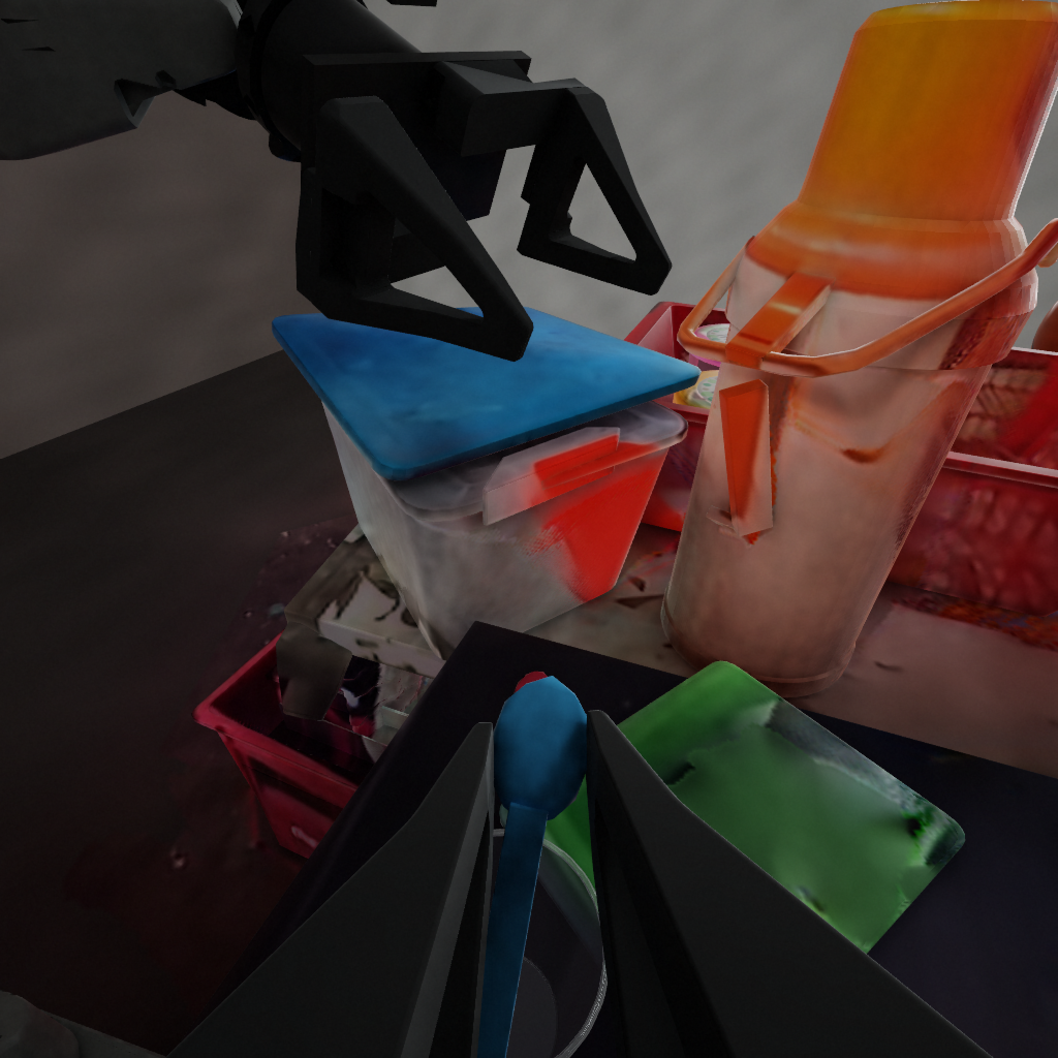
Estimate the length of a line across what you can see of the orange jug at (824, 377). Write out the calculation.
Physical size: about 32.0 cm
Edges: (679, 654), (958, 125)
Size in pixels = sqrt((958 - 679)^2 + (654 - 125)^2) = 598 px
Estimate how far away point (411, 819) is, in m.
0.07
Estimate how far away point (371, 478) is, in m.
0.40
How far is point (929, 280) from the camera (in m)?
0.24
